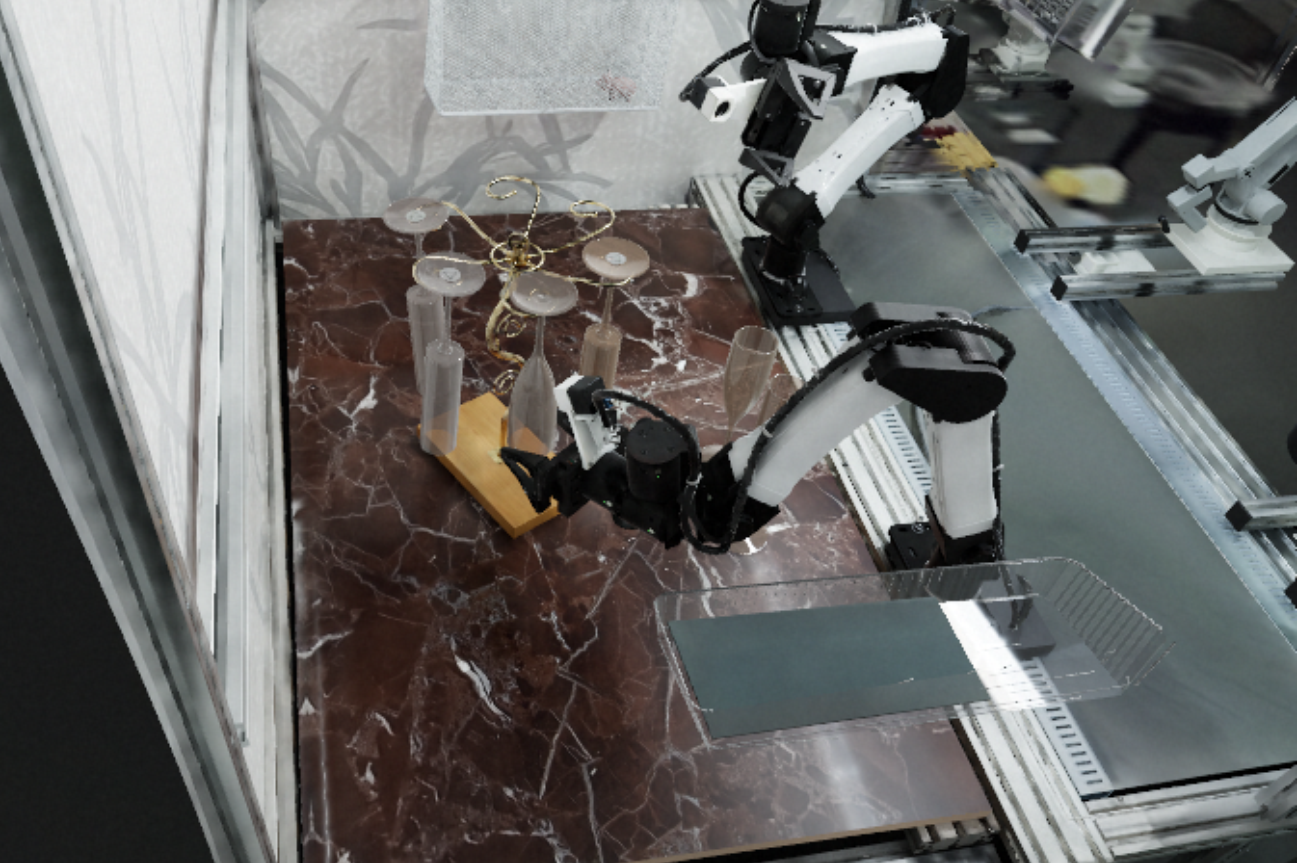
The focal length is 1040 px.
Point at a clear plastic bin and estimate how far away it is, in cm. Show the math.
Position in the image: (1060, 640)
Edge pixels: (905, 570), (919, 723)
Span in the image = √((919 - 905)² + (723 - 570)²) = 154 px
True span ≈ 12.1 cm
Distance = focal length · true span / span in the image = 1040 · 12.1 / 154 = 81.7 cm
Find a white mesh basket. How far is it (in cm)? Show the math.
Position in the image: (434, 83)
Edge pixels: (428, 29), (672, 38)
Span in the image = √((672 - 428)² + (38 - 29)²) = 244 px
True span ≈ 34.8 cm
Distance = focal length · true span / span in the image = 1040 · 34.8 / 244 = 148.3 cm
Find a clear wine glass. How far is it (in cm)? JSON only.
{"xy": [525, 413], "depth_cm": 111.5}
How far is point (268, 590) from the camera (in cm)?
120.9
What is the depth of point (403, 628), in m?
1.167
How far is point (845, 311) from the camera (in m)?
1.579
